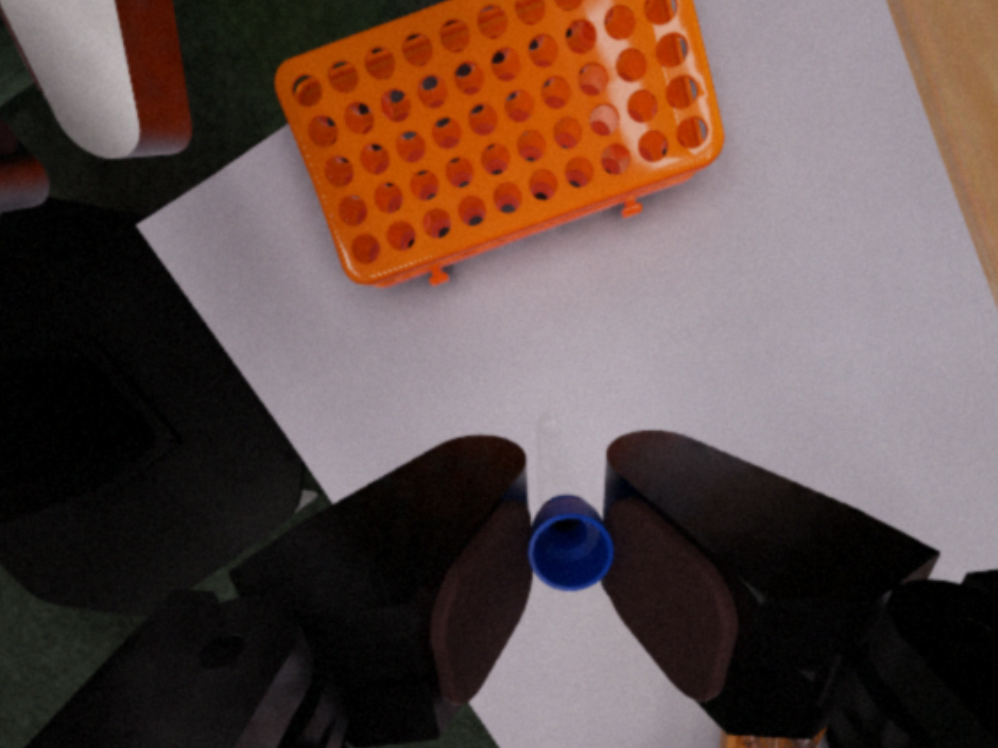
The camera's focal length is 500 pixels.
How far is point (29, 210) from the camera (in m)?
0.632
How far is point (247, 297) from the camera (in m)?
0.347
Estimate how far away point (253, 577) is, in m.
0.073
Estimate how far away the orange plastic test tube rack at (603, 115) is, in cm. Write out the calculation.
True size ≈ 23.4 cm
Edge pixels: (315, 191), (703, 45)
Apparent size = √((703 - 315)² + (191 - 45)²) = 415 px
Depth = focal length · true size / apparent size = 500 · 23.4 / 415 = 28.2 cm
